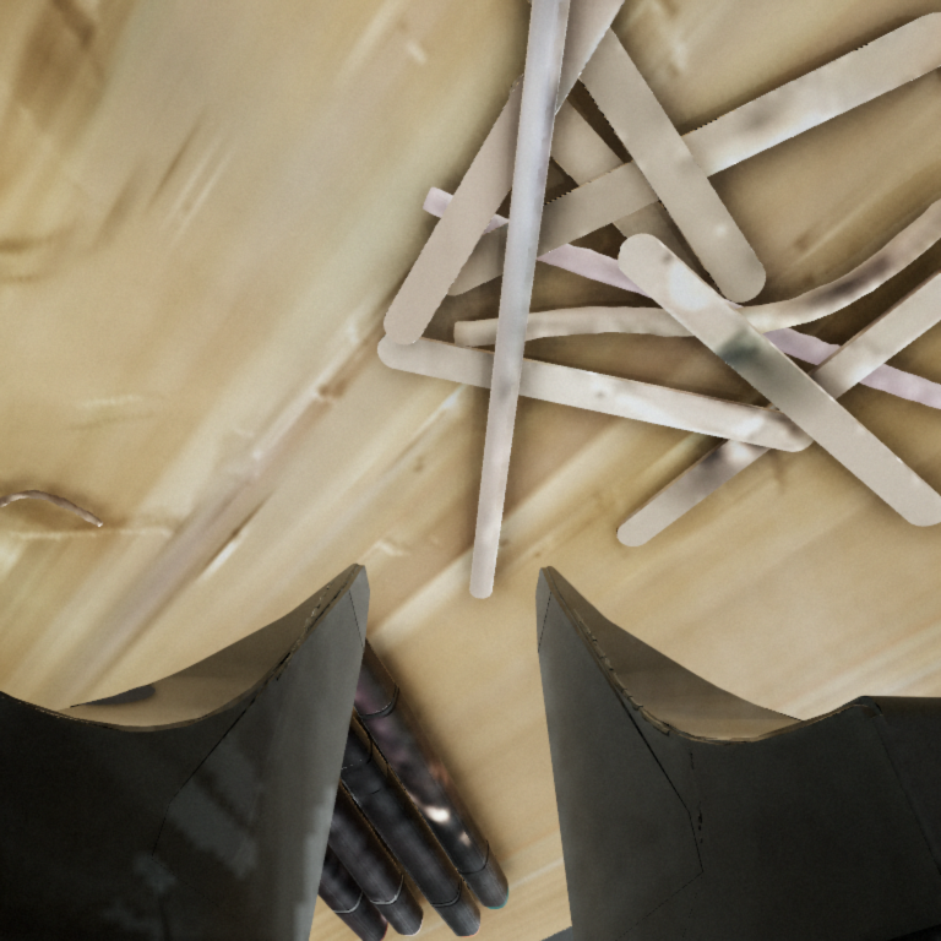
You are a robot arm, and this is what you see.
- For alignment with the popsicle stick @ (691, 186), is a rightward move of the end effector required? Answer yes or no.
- Yes.
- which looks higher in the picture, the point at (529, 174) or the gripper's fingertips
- The point at (529, 174).
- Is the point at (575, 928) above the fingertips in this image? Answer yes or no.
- No.
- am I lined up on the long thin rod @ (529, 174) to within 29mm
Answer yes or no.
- No.
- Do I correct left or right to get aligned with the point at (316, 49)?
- Left.
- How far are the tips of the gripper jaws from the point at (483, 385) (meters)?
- About 0.052m.
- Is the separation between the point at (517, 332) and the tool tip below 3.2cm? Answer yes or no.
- No.
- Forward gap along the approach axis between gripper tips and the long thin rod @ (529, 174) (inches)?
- About 2.1in.
